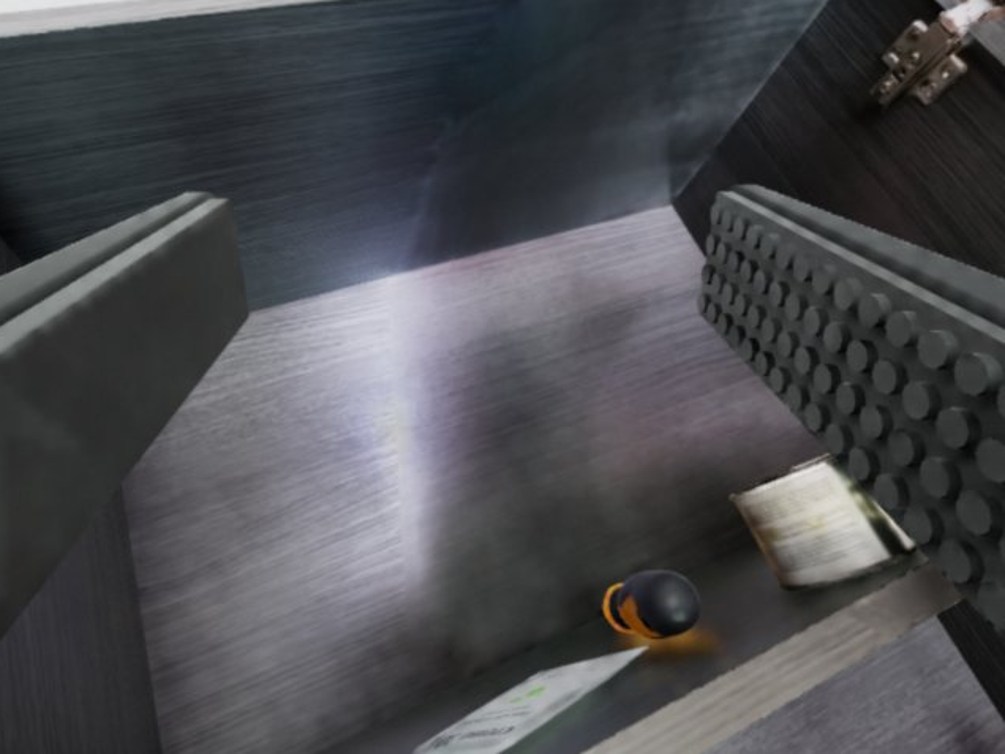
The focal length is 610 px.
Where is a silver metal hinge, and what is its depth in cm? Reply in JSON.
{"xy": [910, 67], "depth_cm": 39.1}
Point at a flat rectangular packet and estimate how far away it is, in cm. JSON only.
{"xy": [487, 729], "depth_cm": 24.9}
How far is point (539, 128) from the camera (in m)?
0.451
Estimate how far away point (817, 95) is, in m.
0.472
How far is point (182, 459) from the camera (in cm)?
46.4
